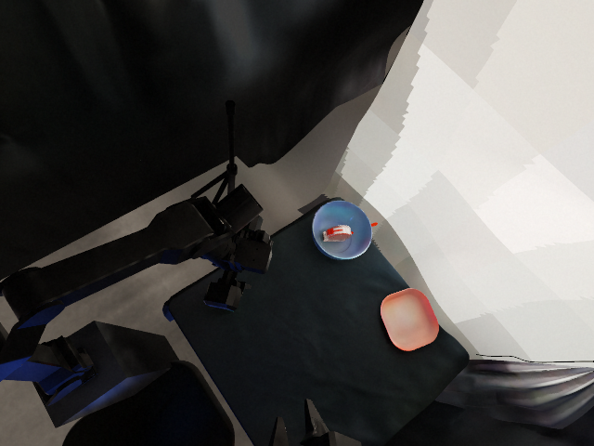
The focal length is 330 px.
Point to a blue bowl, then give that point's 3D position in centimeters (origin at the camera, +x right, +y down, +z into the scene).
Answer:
(358, 223), at (15.7, 0.1, 84.3)

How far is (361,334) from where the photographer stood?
0.781 meters

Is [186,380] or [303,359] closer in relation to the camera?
[303,359]

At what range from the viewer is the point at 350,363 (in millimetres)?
752

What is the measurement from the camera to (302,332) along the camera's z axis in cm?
76.0

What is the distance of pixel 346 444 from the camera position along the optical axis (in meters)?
0.404

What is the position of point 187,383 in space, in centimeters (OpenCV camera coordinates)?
(-37.9, 55.1, 113.8)

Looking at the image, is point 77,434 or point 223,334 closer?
point 223,334

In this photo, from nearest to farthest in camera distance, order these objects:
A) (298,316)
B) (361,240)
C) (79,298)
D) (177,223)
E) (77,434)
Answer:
(79,298), (177,223), (298,316), (361,240), (77,434)

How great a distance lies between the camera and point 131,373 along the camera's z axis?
71.6 cm

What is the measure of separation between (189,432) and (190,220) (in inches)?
38.06

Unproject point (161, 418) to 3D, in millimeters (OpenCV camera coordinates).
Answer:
(-448, 644, 1089)

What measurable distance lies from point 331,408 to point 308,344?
139 mm

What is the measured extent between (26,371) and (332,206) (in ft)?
2.103

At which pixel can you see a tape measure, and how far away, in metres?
[342,232], 0.789 metres

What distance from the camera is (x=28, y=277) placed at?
0.327 meters

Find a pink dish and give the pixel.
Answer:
(419,319)

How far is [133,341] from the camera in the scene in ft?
2.894

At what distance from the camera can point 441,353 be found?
79.5cm

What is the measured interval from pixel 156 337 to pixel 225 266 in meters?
0.805
